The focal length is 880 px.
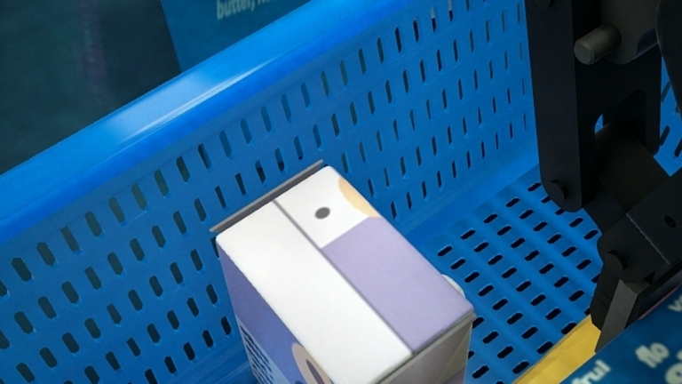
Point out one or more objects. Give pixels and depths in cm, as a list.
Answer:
- blue basket (107, 174): 24.7 cm

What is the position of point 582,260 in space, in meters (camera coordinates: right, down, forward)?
(0.092, 0.026, 0.333)

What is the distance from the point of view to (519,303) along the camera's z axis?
323mm

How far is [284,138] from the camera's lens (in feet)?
0.923

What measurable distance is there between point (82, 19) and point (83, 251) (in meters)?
0.218

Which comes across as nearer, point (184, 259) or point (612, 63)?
point (612, 63)

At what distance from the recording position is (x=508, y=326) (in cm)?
31.8

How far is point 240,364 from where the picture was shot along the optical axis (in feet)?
1.030

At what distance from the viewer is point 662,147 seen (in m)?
0.349

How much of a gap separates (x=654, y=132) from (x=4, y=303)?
0.177 meters

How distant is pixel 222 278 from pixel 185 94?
6.9 cm

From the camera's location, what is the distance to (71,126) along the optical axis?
0.396 metres

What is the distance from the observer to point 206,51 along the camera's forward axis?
316mm

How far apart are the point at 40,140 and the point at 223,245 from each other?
0.610 ft

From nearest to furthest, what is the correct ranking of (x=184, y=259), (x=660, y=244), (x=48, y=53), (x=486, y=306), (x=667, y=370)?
(x=660, y=244), (x=667, y=370), (x=184, y=259), (x=486, y=306), (x=48, y=53)

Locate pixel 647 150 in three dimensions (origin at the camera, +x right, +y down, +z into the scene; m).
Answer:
(0.066, -0.009, 0.188)

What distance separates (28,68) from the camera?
42.0cm

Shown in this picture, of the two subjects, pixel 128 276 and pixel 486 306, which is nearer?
pixel 128 276
